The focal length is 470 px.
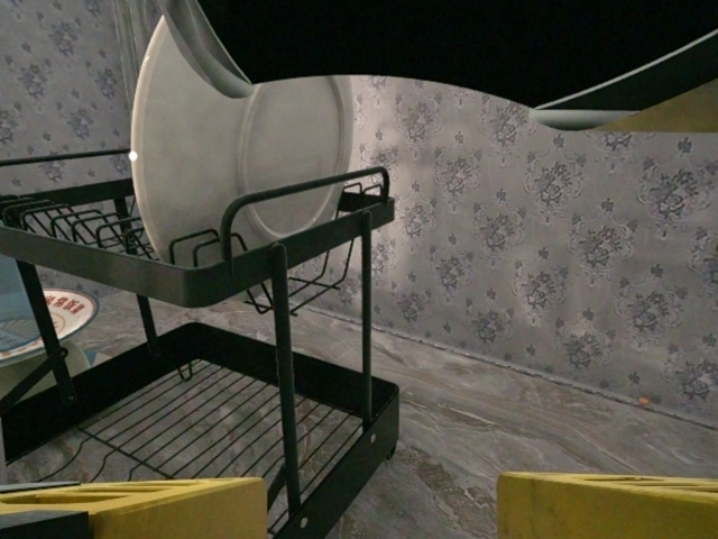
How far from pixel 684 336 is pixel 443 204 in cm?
30.4

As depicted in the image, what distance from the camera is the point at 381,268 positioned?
0.70 metres

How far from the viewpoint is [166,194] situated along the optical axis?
21.6cm

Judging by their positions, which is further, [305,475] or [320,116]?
[305,475]

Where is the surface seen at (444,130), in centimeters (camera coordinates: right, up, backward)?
(10.7, 17.2, -58.6)

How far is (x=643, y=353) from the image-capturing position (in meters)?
0.53

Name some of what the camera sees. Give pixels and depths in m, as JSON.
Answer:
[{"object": "black dish rack", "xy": [264, 261], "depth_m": 0.240}]

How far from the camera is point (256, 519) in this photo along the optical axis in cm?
8.3

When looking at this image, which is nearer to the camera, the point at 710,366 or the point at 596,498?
the point at 596,498

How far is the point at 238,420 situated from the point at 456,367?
0.27 m

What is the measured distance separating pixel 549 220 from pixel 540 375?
7.61 inches

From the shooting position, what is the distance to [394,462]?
439mm

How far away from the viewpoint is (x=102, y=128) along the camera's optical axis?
32.54 inches

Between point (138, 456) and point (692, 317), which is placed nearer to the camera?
point (138, 456)

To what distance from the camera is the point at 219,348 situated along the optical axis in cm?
54.8

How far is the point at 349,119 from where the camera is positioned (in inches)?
12.98

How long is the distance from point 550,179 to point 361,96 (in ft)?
0.89

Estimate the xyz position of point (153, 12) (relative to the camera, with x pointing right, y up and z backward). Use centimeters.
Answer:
(-36.0, 44.8, -82.4)
